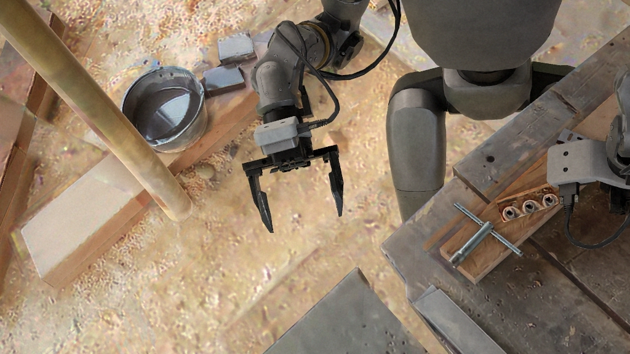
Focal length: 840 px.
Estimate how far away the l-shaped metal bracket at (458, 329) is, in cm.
109.2
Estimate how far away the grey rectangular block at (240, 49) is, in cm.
216.6
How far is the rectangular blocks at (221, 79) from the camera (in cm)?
217.9
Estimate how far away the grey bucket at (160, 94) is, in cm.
215.9
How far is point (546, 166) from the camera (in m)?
1.10
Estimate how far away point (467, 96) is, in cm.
128.3
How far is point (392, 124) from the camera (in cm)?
134.9
